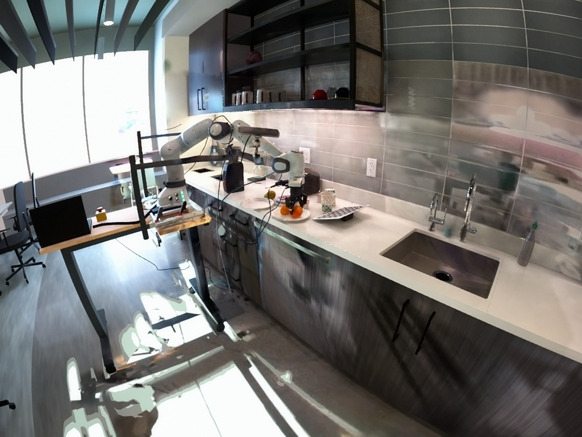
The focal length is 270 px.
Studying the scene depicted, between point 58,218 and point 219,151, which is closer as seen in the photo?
point 58,218

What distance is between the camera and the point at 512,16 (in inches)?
27.28

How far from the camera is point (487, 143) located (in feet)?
3.406

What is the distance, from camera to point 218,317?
1.747m

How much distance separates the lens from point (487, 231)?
112.4 cm

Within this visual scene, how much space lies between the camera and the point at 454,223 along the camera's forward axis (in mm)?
1265

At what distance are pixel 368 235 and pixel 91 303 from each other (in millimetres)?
1767

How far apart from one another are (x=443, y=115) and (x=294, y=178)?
87.3 centimetres

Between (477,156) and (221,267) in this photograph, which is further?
(221,267)

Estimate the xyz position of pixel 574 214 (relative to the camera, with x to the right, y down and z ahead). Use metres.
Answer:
(1.324, -0.020, 0.744)

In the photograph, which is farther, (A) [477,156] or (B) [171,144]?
(B) [171,144]

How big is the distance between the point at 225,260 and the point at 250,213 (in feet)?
2.380

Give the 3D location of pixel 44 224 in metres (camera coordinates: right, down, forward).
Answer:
(-1.380, 0.033, 1.053)

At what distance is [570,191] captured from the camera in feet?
2.453

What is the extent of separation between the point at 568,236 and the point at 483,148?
628 mm

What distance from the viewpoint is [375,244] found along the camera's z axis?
1206mm

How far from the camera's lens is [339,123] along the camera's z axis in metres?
1.705
